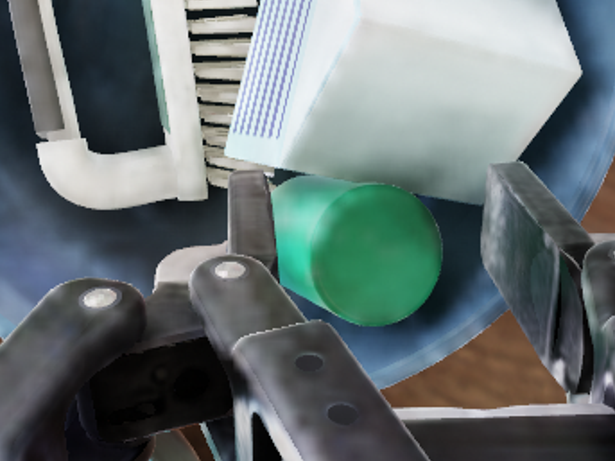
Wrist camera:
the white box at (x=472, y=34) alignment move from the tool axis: 0.7 inches right; 1.3 inches up
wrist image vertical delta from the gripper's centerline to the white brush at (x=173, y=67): 0.4 inches up
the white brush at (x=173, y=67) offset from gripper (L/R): 1.7 inches left
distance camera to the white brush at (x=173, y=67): 8.8 inches
